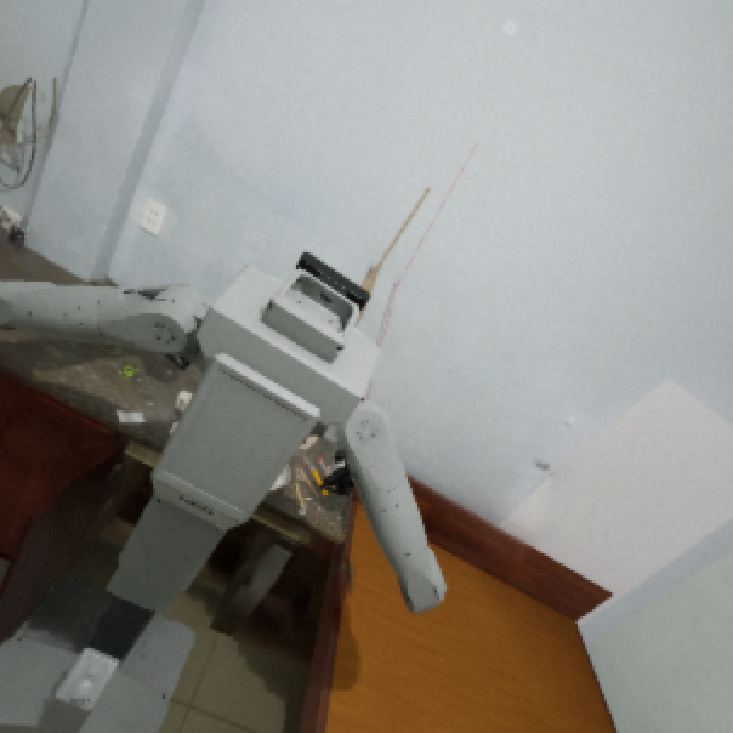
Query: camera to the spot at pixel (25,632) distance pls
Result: ~133.2 cm
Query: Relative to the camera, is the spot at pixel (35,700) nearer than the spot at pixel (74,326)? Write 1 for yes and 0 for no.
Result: 0
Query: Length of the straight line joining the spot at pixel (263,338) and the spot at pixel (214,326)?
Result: ~7.1 cm
